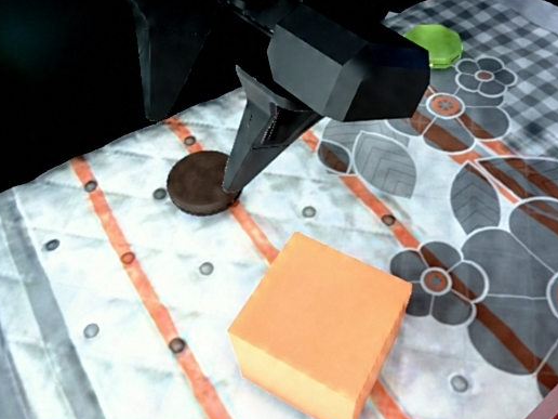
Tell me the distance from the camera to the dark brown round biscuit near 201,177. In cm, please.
32.3

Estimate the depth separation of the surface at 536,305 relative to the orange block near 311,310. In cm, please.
5.7

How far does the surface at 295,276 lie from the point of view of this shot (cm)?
22.6

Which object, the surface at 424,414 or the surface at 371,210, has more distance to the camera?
surface at 371,210

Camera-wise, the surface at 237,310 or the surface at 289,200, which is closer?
surface at 237,310

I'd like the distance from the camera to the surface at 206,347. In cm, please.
26.9

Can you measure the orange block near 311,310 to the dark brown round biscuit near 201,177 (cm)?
13.8

